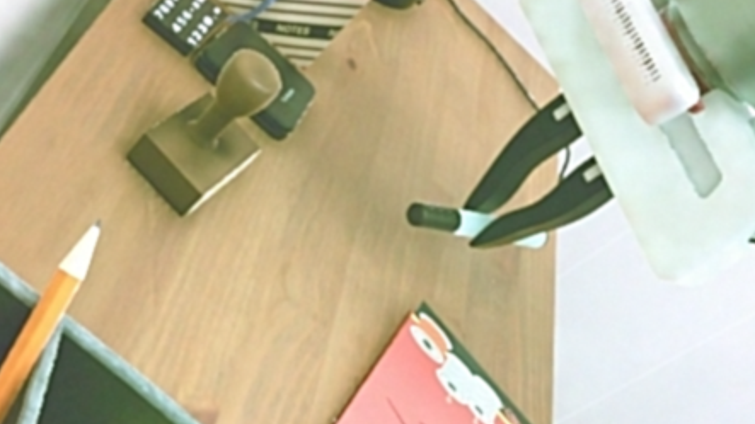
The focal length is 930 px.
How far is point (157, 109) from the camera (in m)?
0.490
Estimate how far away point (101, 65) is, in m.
0.476
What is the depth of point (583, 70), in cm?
49.9
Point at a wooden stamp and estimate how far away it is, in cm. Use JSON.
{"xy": [174, 155], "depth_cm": 44.8}
